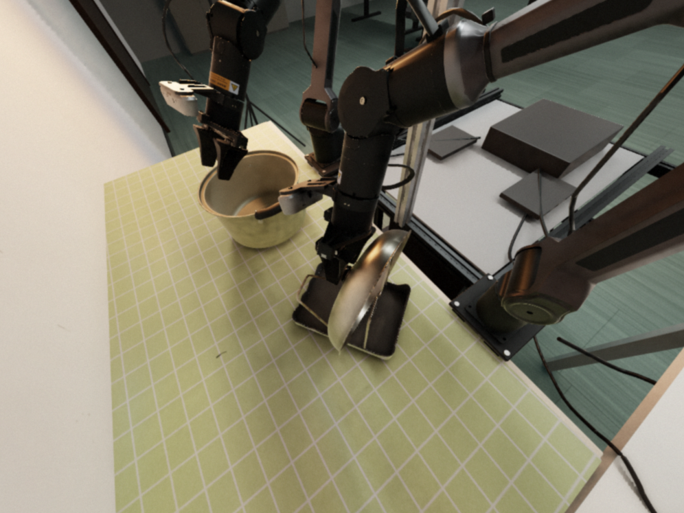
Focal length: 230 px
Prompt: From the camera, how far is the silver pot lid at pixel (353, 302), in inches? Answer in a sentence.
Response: The estimated depth of the silver pot lid at pixel (353, 302) from the camera is 10.5 inches.

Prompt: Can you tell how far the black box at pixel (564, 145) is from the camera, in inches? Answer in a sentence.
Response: The picture puts the black box at pixel (564, 145) at a depth of 23.6 inches.

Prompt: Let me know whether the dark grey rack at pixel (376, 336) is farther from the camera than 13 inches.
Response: yes

